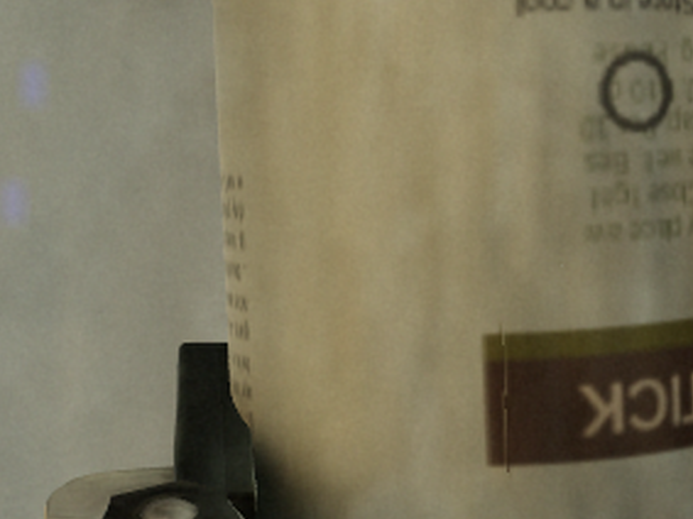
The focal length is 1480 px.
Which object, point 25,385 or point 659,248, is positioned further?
point 25,385

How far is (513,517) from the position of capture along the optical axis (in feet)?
0.41

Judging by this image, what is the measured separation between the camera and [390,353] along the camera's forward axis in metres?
0.13

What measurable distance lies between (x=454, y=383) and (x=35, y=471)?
0.698 ft

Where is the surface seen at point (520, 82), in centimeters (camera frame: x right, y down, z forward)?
(1.5, -1.5, 12.4)

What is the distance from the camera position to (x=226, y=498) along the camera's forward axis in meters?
0.13

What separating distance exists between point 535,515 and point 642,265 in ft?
0.08

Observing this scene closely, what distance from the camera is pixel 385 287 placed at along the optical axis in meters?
0.13

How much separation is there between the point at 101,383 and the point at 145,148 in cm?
5.6

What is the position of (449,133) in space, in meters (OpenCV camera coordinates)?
(0.009, -0.011, 0.125)

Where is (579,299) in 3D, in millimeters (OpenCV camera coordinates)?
(20, 3, 126)

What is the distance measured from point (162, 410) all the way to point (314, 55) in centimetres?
24.3

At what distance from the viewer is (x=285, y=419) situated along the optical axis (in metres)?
0.14

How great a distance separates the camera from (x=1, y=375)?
1.015 ft

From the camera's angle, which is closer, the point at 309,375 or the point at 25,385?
the point at 309,375

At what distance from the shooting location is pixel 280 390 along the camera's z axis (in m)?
0.14

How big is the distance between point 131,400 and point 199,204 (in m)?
0.05

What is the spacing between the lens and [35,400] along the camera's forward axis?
32.0cm

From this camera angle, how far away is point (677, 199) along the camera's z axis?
0.13 meters
